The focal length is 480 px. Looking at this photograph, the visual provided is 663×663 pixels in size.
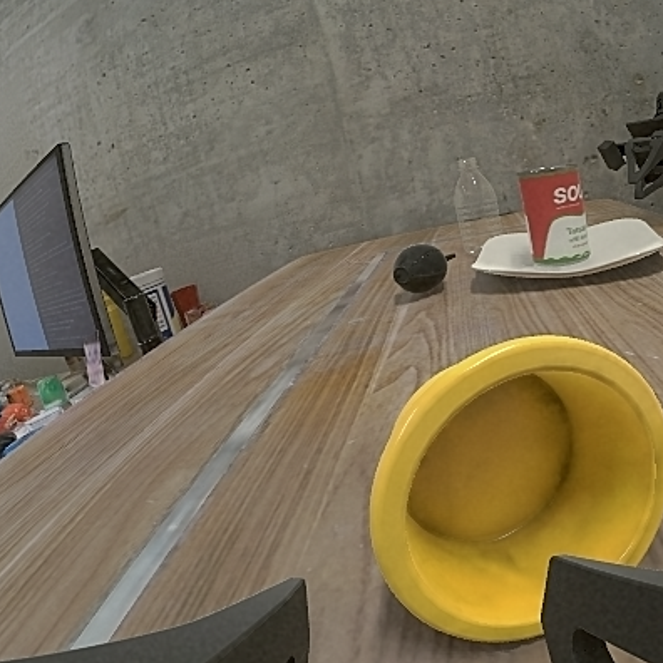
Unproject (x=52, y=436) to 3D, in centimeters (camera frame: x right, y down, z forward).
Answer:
(-26.2, 9.5, 39.4)

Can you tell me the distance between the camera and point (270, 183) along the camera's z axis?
1.128 meters

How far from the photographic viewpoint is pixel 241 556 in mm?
185

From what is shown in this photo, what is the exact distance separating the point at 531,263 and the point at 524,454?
397mm

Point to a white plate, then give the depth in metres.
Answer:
[630, 238], 0.476 metres

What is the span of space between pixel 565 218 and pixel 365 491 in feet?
1.202

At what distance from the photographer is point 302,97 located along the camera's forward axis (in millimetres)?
1037

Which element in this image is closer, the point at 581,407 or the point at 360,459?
the point at 581,407

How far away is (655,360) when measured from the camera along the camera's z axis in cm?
23.3

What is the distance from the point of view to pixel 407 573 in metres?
0.105

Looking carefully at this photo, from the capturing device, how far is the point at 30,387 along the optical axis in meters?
1.423

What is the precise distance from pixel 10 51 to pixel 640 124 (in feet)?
5.866

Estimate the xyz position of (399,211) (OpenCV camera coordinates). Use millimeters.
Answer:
(151, -273, 1068)

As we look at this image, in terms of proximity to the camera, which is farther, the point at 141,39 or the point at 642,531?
the point at 141,39

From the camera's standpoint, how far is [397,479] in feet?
0.342

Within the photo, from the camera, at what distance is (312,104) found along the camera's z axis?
3.401 ft

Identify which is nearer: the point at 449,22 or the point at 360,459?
the point at 360,459

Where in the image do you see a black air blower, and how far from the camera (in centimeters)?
[416,262], 47.6 centimeters

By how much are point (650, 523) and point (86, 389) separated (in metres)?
1.239
